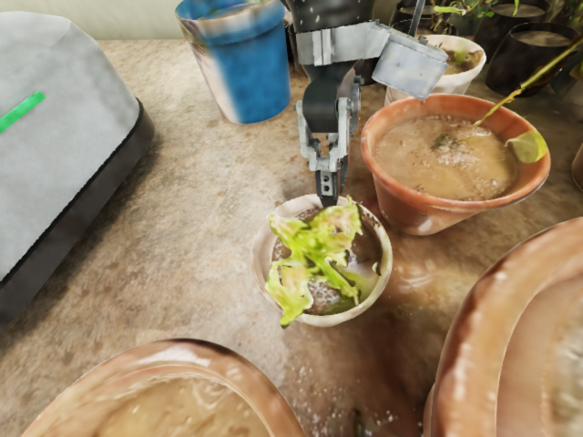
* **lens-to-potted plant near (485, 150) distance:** 30.2 centimetres.
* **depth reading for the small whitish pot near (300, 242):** 19.3 centimetres.
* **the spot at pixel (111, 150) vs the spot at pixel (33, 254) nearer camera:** The spot at pixel (33, 254).
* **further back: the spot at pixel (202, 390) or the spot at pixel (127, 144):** The spot at pixel (127, 144).
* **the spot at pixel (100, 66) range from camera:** 40.5 centimetres.
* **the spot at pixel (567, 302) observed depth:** 12.9 centimetres.
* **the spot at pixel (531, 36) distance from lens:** 48.2 centimetres.
